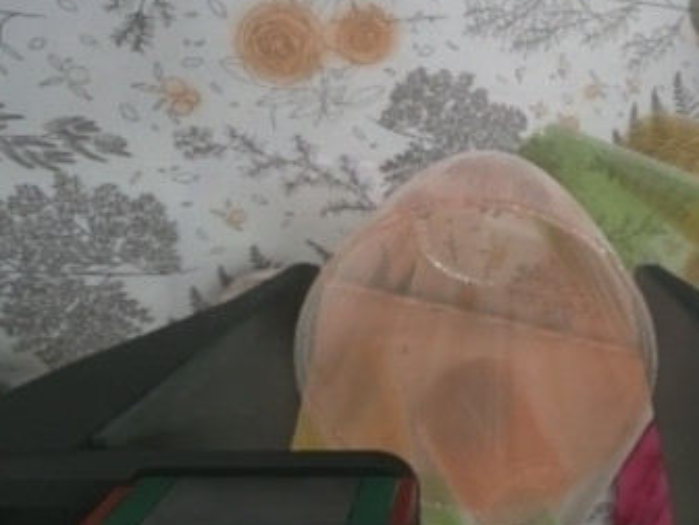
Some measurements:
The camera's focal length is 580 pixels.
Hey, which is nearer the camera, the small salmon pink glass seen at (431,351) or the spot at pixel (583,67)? The small salmon pink glass seen at (431,351).
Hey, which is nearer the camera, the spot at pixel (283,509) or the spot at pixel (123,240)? The spot at pixel (283,509).
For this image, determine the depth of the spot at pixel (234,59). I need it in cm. About 28.9 cm.
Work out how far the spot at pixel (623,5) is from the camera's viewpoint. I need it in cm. About 30.5 cm.
